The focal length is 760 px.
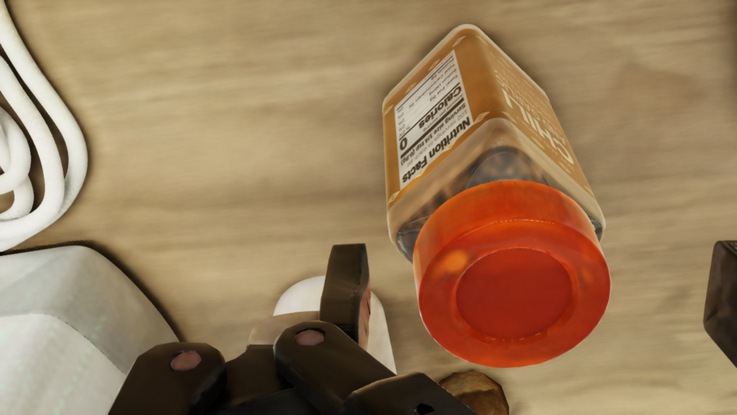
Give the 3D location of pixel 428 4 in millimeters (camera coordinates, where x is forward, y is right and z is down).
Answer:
(242, 19, -65)

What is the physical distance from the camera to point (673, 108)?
0.858 feet

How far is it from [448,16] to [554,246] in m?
0.108

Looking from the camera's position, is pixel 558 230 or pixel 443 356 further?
pixel 443 356

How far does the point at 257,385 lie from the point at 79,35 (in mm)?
174

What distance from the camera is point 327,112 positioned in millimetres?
262

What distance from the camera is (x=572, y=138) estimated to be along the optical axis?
268 millimetres

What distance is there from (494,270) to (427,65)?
0.312ft

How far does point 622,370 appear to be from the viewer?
1.077 feet

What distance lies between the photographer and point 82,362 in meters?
0.244

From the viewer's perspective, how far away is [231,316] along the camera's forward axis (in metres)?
0.311

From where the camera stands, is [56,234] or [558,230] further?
[56,234]

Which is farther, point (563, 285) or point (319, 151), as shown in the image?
point (319, 151)

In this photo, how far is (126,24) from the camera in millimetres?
245

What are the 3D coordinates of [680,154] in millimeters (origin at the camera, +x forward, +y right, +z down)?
(271, 112, -19)

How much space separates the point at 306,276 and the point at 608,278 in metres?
0.154

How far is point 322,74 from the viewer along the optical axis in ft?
0.835
